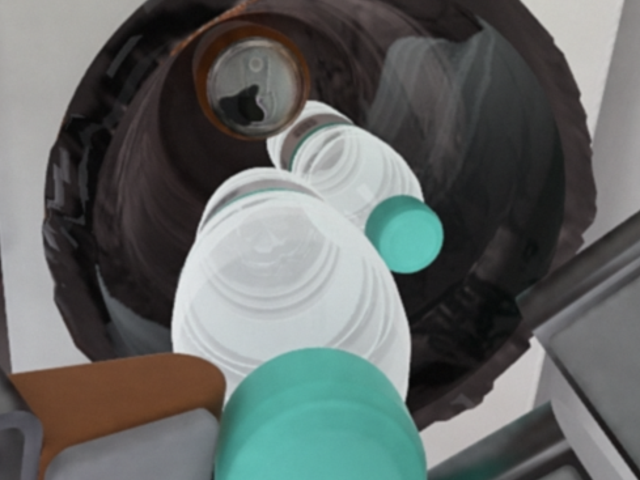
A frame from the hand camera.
From the viewpoint of this photo, the orange can @ [229, 76] is 31.2 centimetres away.
Of the spot at pixel [7, 425] and the spot at pixel [156, 45], the one sitting further away is the spot at pixel [156, 45].
Measured in 3D, the distance from the spot at pixel [54, 429] to the orange can @ [229, 76] is 26.3 centimetres.
From the lens, the spot at pixel [484, 222] is about 27.9 centimetres away.
Going straight from the spot at pixel [424, 72] to the spot at pixel [77, 400] covers 25.3 centimetres.
Between the spot at pixel [424, 72] and the spot at pixel [54, 429], the one closer to the camera is the spot at pixel [54, 429].
The distance from the camera to the spot at pixel [77, 400] is 8.1 centimetres.
Relative to the camera, the spot at pixel [388, 453] sits at a depth of 8.7 centimetres.
